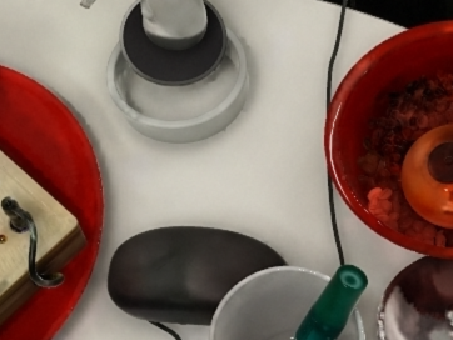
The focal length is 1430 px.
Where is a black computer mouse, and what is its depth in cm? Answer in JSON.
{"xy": [142, 276], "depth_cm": 85.3}
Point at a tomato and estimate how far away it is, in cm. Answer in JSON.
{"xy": [438, 161], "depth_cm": 83.7}
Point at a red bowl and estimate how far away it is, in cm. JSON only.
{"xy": [369, 93], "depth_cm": 89.4}
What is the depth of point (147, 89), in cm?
96.3
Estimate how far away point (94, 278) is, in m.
0.895
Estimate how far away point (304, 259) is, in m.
0.882
